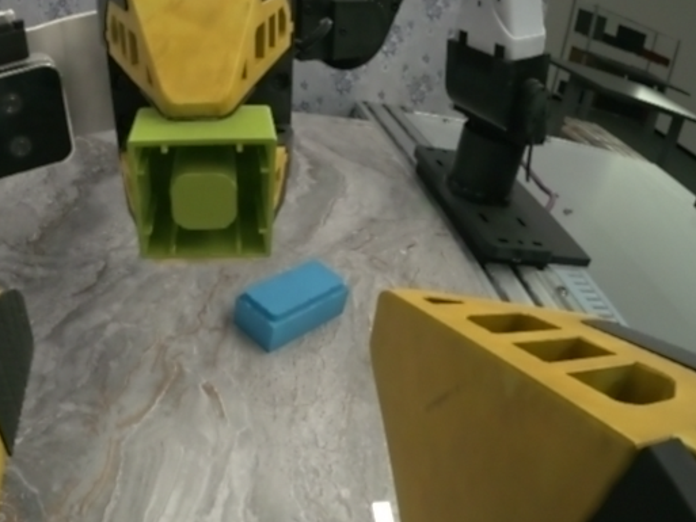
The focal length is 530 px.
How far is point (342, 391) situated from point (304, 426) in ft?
0.11

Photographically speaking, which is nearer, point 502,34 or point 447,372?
point 447,372

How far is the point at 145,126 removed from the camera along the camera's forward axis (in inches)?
4.20

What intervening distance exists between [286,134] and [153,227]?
7.7 cm

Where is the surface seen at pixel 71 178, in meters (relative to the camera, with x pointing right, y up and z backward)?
(-0.231, 0.072, -0.399)

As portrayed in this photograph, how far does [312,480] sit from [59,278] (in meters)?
0.20

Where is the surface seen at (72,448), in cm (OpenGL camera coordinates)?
(-11.8, -8.5, -20.0)

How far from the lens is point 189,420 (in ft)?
0.76

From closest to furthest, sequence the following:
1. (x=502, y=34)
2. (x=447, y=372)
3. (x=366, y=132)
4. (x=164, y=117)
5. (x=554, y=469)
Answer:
(x=554, y=469) < (x=447, y=372) < (x=164, y=117) < (x=502, y=34) < (x=366, y=132)

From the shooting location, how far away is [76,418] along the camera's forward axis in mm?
214

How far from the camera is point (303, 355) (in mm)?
289

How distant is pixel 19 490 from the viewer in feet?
0.57

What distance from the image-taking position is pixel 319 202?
1.471 ft

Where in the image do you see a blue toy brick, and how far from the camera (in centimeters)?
(274,319), 27.6 centimeters

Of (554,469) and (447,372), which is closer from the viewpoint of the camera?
(554,469)

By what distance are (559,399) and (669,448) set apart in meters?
0.01

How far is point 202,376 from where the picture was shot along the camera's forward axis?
10.17 inches

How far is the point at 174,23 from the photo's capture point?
4.34 inches
